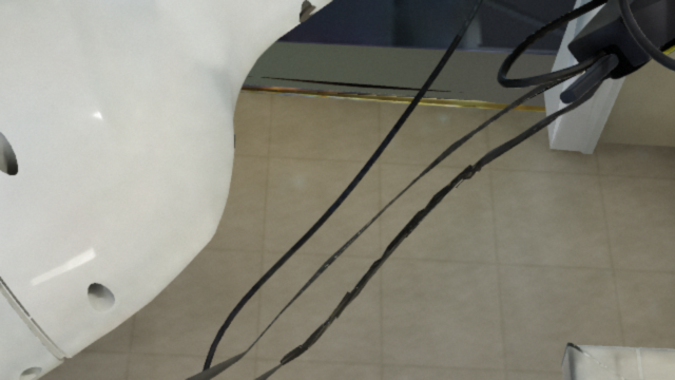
(1) Is the spot at pixel (64, 2) further away from the camera than the spot at pixel (188, 340)?
Solution: No
(2) does the spot at pixel (370, 232) sit further than 4 m away from the lens
Solution: No
(3) If I'm looking through this camera, how far away is the spot at pixel (232, 217)? Tell me briefly.
Solution: Maybe 2.22 m.
(4) Estimate the camera's range to the spot at pixel (300, 366). Tell me briefly.
Solution: 2.04 m.
(5) Depth estimate for the spot at pixel (558, 305), please. Tell me briefly.
Solution: About 2.16 m from the camera.
(6) What distance separates the spot at pixel (250, 166) from the camera? Tell me briefly.
Solution: Estimated at 2.29 m.
